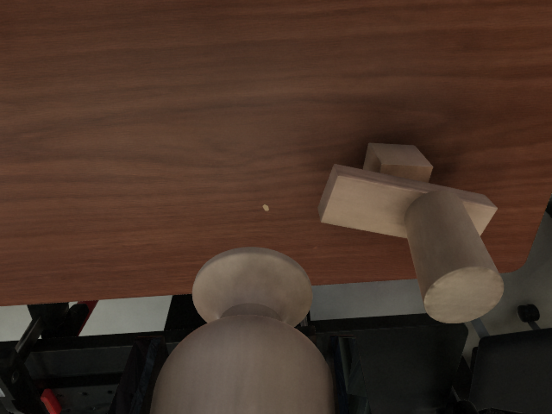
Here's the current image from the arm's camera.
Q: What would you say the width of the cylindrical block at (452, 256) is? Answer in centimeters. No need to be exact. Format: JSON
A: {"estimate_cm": 3}
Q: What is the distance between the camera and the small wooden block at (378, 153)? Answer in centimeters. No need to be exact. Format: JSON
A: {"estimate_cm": 21}
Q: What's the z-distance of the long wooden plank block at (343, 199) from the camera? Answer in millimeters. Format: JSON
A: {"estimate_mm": 198}
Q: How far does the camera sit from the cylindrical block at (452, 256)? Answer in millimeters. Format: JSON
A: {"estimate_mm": 152}
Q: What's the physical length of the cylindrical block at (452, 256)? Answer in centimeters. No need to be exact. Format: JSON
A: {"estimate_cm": 6}
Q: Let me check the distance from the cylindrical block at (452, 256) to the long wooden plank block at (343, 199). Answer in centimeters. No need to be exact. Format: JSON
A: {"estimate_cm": 6}
